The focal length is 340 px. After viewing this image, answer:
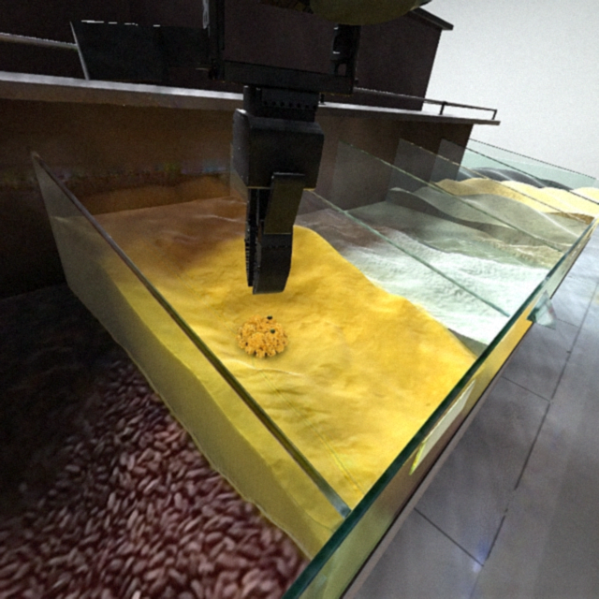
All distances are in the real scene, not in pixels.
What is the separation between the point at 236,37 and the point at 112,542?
810 millimetres

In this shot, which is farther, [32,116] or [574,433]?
[574,433]

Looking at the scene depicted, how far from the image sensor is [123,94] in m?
0.40

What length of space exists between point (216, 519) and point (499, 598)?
3.031 ft

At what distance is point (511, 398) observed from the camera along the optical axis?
1.37 metres

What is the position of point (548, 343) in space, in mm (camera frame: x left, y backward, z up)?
(-1261, -1728, -225)

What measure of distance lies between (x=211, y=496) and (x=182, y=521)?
1.03 inches

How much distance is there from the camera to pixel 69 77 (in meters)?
0.50

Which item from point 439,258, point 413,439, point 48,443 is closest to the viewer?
point 413,439

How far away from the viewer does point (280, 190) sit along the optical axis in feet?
0.80

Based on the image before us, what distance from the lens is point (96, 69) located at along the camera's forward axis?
19.4 centimetres

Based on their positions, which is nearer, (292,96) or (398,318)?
(292,96)

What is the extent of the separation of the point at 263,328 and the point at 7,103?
0.39 m

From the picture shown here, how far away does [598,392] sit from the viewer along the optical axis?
4.760ft

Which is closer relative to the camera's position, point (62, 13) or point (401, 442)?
point (401, 442)

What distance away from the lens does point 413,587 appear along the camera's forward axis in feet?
2.62

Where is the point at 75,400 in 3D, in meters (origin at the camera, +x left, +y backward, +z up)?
(0.227, -0.347, -0.102)

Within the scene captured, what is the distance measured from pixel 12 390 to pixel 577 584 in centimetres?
124.5

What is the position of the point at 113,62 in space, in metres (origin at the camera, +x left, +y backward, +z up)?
(0.106, -0.195, 0.135)

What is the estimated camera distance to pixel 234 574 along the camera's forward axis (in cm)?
22.4

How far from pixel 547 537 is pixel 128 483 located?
3.749 feet

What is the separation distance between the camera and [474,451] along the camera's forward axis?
1135 mm

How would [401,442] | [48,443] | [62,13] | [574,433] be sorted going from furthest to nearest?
[574,433] > [62,13] > [48,443] > [401,442]
